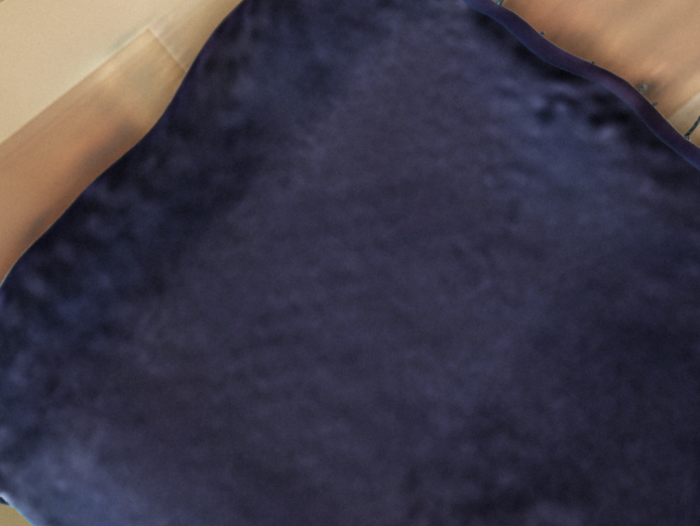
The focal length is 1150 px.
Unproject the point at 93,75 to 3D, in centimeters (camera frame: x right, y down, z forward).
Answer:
(-4.0, -2.9, 18.1)

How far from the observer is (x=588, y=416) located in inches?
6.33

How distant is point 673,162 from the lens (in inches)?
6.46

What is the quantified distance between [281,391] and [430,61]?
53 millimetres

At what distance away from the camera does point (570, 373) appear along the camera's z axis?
16.2 cm

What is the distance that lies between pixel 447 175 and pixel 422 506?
4.8cm

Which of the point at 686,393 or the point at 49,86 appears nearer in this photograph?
the point at 686,393

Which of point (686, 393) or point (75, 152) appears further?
point (75, 152)

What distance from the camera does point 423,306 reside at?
165mm

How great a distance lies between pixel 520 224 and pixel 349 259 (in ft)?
0.08

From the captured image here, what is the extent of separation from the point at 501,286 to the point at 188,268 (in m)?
0.04

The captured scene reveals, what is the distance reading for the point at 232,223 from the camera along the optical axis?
0.17 m

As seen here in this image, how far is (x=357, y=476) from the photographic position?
0.16 metres

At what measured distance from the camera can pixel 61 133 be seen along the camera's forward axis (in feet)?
0.59

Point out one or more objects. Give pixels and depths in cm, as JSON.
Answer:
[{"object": "dark purple towel", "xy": [241, 372], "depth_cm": 16.5}]

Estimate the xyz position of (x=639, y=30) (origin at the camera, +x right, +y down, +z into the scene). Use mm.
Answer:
(45, -36, 177)

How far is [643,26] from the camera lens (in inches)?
6.96
